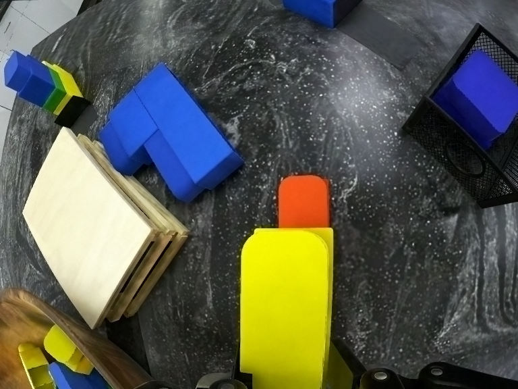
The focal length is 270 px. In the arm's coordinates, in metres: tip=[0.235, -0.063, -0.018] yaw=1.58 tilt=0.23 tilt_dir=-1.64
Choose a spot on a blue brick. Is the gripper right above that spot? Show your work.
Blue brick: at (30, 84)
Where the gripper would land: (297, 332)
Offset right in the picture ≈ -0.275 m
Offset up in the picture ≈ 0.207 m
Picture right, in the arm's axes = (cos(yaw), sin(yaw)) = (cos(1.58), sin(1.58)) = (-0.009, 1.000)
Picture up, in the arm's axes = (-sin(yaw), cos(yaw)) = (-1.000, -0.009)
Move = offset right × picture right + offset up × picture up = -0.275 × (-0.009, 1.000) + 0.207 × (-1.000, -0.009) = (-0.205, -0.277) m
Goal = tip + move = (0.235, -0.063) + (-0.205, -0.277) = (0.030, -0.340) m
Length of the move = √((-0.205)² + (-0.277)²) = 0.345 m
Lined up (within 0.02 m)? 0.345 ≥ 0.02, so no
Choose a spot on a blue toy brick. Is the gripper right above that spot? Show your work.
Blue toy brick: at (199, 163)
Where the gripper would land: (297, 332)
Offset right in the picture ≈ -0.076 m
Offset up in the picture ≈ 0.110 m
Picture right, in the arm's axes = (cos(yaw), sin(yaw)) = (cos(1.58), sin(1.58)) = (-0.009, 1.000)
Picture up, in the arm's axes = (-sin(yaw), cos(yaw)) = (-1.000, -0.009)
Move = offset right × picture right + offset up × picture up = -0.076 × (-0.009, 1.000) + 0.110 × (-1.000, -0.009) = (-0.109, -0.077) m
Goal = tip + move = (0.235, -0.063) + (-0.109, -0.077) = (0.126, -0.140) m
Length of the move = √((-0.109)² + (-0.077)²) = 0.133 m
Lined up (within 0.02 m)? 0.133 ≥ 0.02, so no
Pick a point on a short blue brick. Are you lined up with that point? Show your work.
Short blue brick: at (121, 131)
Where the gripper would land: (297, 332)
Offset right in the picture ≈ -0.164 m
Offset up in the picture ≈ 0.150 m
Picture right, in the arm's axes = (cos(yaw), sin(yaw)) = (cos(1.58), sin(1.58)) = (-0.009, 1.000)
Picture up, in the arm's axes = (-sin(yaw), cos(yaw)) = (-1.000, -0.009)
Move = offset right × picture right + offset up × picture up = -0.164 × (-0.009, 1.000) + 0.150 × (-1.000, -0.009) = (-0.149, -0.165) m
Goal = tip + move = (0.235, -0.063) + (-0.149, -0.165) = (0.086, -0.228) m
Length of the move = √((-0.149)² + (-0.165)²) = 0.222 m
Lined up (within 0.02 m)? 0.222 ≥ 0.02, so no
